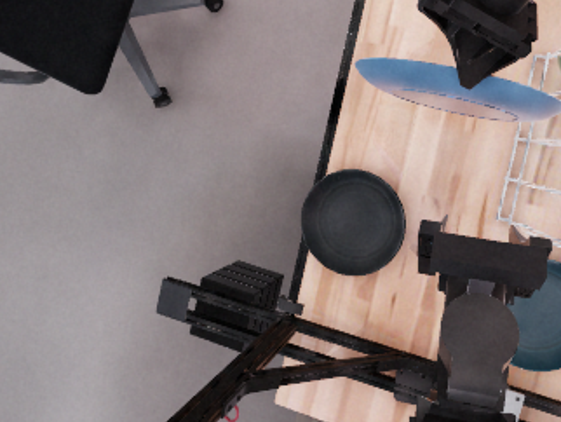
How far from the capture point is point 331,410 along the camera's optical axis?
2.969ft

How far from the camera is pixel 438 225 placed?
0.42m

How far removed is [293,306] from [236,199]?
97.6 cm

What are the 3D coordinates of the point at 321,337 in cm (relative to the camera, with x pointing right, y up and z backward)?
(8.5, -23.4, -87.3)

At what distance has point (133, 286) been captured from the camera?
205.9 cm

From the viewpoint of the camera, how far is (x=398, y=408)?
852 millimetres

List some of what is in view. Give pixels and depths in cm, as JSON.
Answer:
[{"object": "black plate", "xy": [359, 225], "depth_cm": 83.1}, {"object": "blue plate", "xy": [434, 84], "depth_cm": 44.3}]

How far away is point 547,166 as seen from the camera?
69.3 centimetres

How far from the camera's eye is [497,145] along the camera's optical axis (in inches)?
28.40

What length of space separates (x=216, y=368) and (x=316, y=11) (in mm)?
1440

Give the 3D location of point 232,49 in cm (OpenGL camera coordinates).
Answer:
(-16.7, 61.9, -175.7)

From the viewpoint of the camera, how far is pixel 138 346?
82.06 inches

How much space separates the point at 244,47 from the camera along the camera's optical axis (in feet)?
5.70

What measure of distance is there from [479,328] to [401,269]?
504mm
